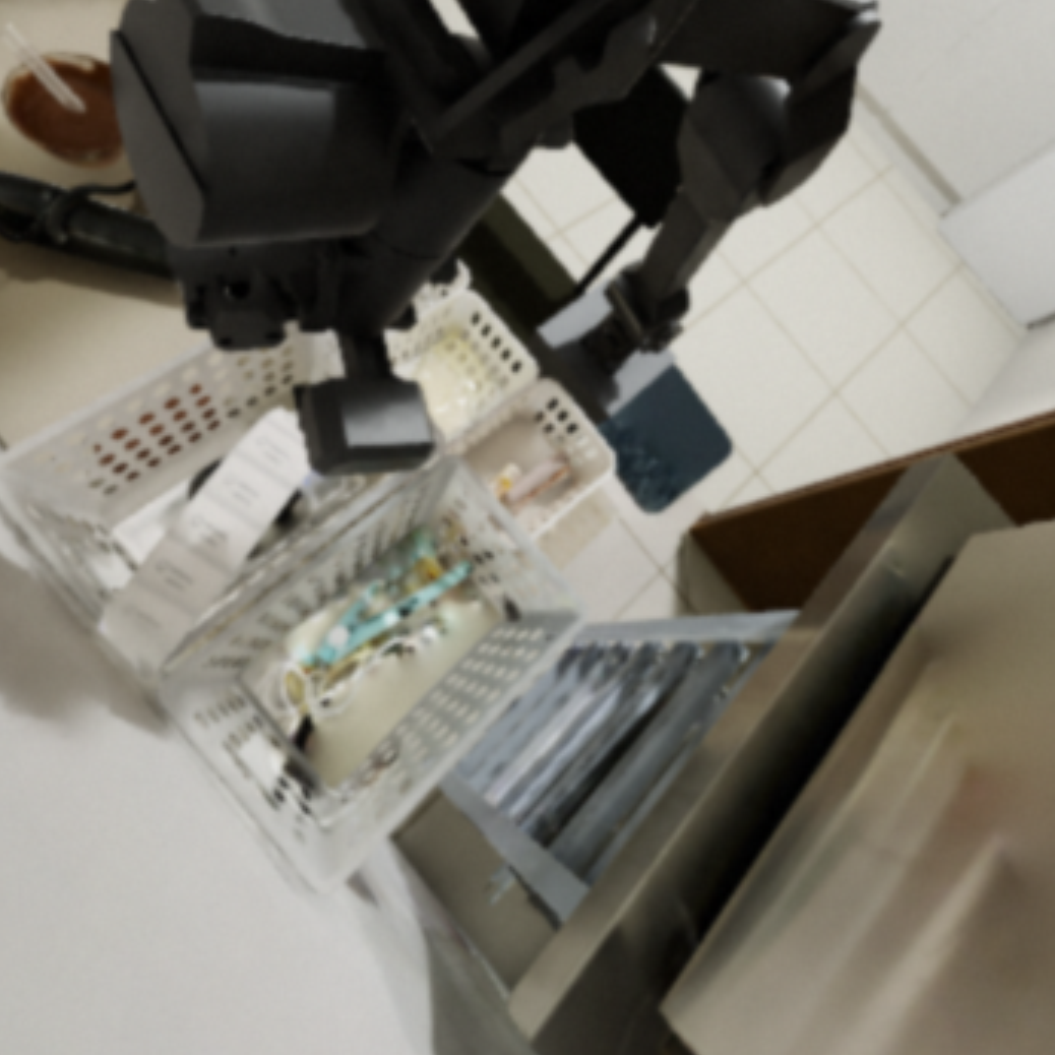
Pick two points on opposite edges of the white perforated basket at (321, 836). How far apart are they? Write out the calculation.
True size ≈ 29.6 cm
Opposite edges: (235, 795), (536, 544)
Size in pixels = sqrt((536 - 235)^2 + (795 - 544)^2) = 392 px
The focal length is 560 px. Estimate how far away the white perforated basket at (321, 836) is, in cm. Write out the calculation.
Distance from the camera = focal length * true size / size in pixels = 560 * 29.6 / 392 = 42.3 cm
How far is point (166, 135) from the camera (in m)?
0.147
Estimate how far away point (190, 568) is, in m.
0.386
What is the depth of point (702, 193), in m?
0.386
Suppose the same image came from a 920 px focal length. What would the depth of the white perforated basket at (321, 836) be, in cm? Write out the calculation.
Distance from the camera = focal length * true size / size in pixels = 920 * 29.6 / 392 = 69.5 cm
